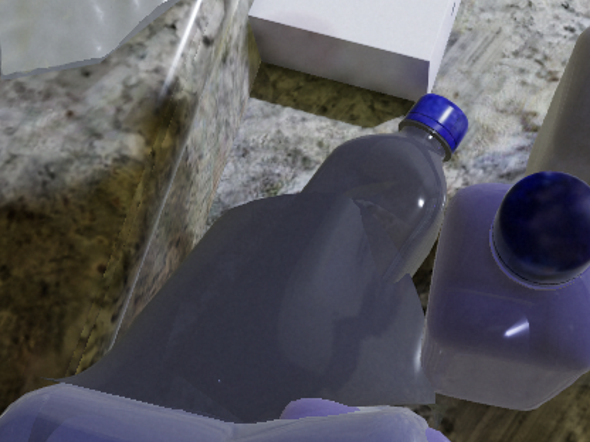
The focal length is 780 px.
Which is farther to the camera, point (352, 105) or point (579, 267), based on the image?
point (352, 105)

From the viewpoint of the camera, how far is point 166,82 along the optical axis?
32.0cm

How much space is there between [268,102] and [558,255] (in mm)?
261

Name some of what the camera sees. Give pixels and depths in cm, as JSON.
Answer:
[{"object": "clear bottle", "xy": [390, 207], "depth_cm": 34.5}]

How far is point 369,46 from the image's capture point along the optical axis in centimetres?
39.1

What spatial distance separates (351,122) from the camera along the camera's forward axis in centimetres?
42.9

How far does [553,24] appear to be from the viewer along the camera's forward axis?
17.12 inches

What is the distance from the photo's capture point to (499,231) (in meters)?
0.215

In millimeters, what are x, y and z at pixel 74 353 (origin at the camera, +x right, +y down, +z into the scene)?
(-78, 47, 288)

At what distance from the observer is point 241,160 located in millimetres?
430

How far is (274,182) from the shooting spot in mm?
423

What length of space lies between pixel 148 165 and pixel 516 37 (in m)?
0.237

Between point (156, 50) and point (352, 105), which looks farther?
point (352, 105)

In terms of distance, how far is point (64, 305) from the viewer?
29.0cm

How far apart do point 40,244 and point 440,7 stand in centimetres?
22.7

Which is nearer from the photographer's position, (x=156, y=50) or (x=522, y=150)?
(x=156, y=50)

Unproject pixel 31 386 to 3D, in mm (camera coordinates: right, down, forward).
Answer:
(-91, 57, 281)

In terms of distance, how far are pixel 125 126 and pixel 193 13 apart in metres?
0.058
